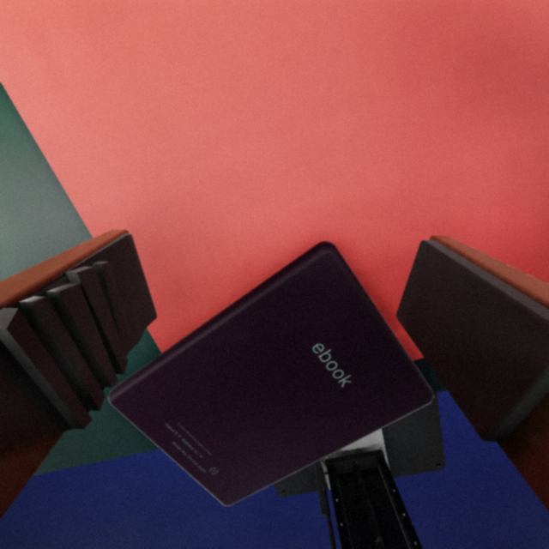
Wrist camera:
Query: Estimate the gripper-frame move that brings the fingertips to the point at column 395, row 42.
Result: 4.8 centimeters to the right, 6.9 centimeters up, 7.2 centimeters forward
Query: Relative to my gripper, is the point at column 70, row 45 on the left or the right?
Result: left
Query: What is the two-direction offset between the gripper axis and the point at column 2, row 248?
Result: 14.5 centimeters to the left, 1.5 centimeters down
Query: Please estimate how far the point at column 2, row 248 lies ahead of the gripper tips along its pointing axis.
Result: approx. 5.8 centimeters
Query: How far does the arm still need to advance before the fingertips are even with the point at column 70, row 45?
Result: approx. 7.4 centimeters
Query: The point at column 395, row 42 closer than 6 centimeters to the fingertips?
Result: no
